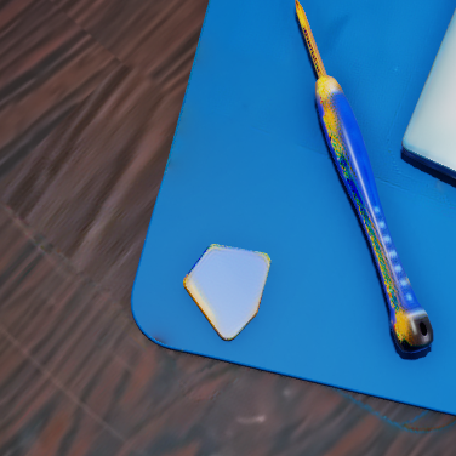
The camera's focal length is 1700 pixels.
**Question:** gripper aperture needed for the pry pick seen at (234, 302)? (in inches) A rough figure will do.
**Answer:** Roughly 1 inch.

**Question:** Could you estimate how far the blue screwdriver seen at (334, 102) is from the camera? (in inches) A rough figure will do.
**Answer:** Roughly 21 inches.

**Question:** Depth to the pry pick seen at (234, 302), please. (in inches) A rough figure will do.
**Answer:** It's roughly 21 inches from the lens.

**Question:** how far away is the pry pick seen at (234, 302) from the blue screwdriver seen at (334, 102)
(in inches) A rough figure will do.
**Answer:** It comes to 3 inches.

